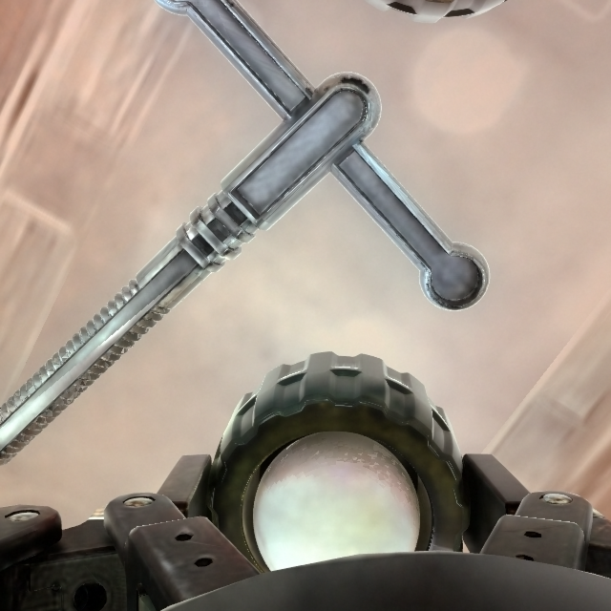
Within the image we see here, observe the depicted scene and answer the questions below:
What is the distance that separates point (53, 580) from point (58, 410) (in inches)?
3.57

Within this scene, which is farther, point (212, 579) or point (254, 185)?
point (254, 185)

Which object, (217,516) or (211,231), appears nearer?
(217,516)

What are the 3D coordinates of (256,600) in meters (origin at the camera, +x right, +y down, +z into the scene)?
(-0.003, 0.016, 0.038)

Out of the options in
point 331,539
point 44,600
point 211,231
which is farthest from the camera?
point 211,231

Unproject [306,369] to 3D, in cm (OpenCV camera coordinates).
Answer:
(0.0, 1.5, 16.2)

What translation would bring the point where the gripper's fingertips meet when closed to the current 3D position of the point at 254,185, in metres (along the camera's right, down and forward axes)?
(-0.020, -0.076, 0.005)

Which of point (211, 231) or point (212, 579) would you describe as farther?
point (211, 231)

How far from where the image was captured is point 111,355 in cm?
19.2

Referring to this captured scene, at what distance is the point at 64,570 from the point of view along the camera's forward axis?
115 mm

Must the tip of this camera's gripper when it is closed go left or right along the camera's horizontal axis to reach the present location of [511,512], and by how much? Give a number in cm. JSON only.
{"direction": "right", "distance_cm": 3.2}

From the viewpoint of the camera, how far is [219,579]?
0.274ft

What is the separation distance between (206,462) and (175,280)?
5.2 centimetres

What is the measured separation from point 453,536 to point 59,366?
0.11m

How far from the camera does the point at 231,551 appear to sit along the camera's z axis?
0.09 meters

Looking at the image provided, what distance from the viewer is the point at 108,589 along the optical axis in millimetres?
117

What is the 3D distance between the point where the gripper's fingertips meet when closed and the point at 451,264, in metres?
0.06

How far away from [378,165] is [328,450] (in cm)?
7.0

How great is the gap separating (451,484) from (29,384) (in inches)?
4.73

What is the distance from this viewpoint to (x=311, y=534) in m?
0.14

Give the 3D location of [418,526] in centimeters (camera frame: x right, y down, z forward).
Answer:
(2.4, 4.7, 14.9)

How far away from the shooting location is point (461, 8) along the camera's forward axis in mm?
151

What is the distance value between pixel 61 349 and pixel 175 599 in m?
0.13

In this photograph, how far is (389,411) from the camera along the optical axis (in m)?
0.15

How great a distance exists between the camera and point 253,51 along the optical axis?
168mm

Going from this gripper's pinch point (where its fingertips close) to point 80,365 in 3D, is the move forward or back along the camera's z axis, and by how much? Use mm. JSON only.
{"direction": "forward", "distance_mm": 23}

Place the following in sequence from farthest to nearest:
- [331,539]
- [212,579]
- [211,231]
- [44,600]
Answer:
[211,231] → [331,539] → [44,600] → [212,579]
